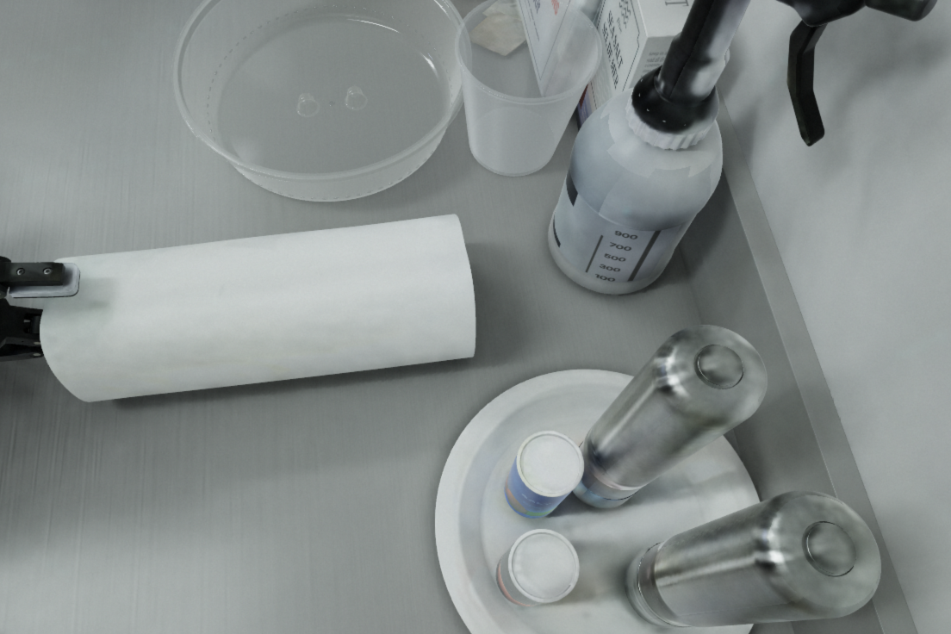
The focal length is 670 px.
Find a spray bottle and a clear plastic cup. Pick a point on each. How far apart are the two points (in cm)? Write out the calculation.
Spray bottle: pixel (611, 233), depth ≈ 47.9 cm
Clear plastic cup: pixel (549, 55), depth ≈ 57.1 cm
Gap in the image plane ≈ 16.9 cm
Depth gap = 57.1 − 47.9 = 9.2 cm
Distance = √(gap in the image plane² + depth gap²) = √(16.9² + 9.2²) = 19.2 cm
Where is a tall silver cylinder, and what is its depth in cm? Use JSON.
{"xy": [680, 408], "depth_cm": 29.7}
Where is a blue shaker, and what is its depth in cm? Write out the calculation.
Location: (541, 463)
Opposite edges: (518, 450), (565, 497)
Size in pixels = √((565 − 518)² + (497 − 450)²) = 66 px
Real size ≈ 4.0 cm
Distance from the camera = focal length × real size / size in pixels = 670 × 4.0 / 66 = 40.6 cm
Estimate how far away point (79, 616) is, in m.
0.46
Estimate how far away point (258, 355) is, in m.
0.46
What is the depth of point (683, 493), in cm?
48.8
